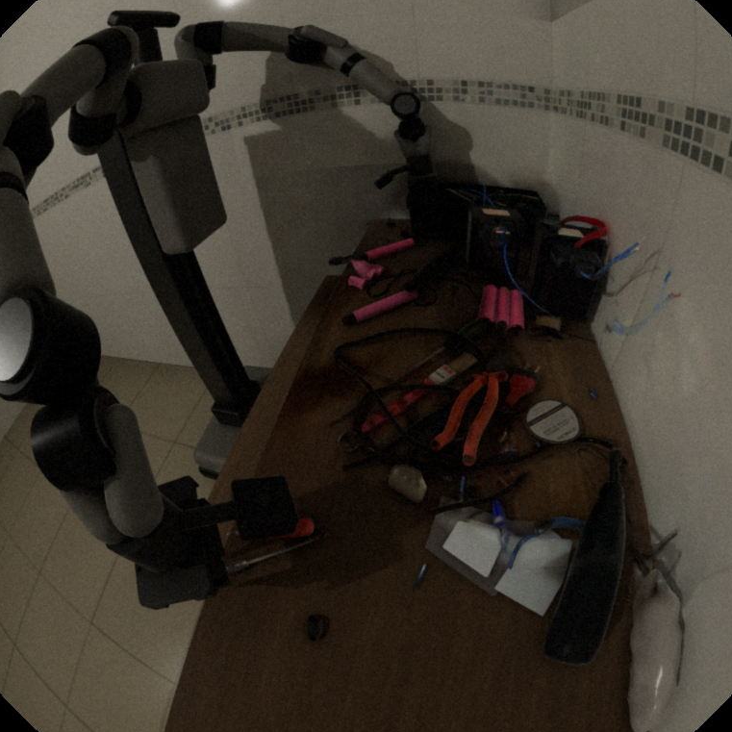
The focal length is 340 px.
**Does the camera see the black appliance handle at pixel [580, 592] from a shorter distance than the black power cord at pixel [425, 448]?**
yes

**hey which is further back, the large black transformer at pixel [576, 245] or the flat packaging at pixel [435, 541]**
large black transformer

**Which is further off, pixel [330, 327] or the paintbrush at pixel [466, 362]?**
pixel [330, 327]

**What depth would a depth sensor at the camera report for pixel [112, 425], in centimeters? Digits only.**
15.0

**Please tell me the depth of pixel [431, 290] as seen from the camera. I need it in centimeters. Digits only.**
58.7

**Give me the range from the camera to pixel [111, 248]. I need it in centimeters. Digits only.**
117.0

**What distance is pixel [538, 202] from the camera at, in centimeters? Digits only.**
66.4

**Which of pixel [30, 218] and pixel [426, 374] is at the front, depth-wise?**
pixel [30, 218]

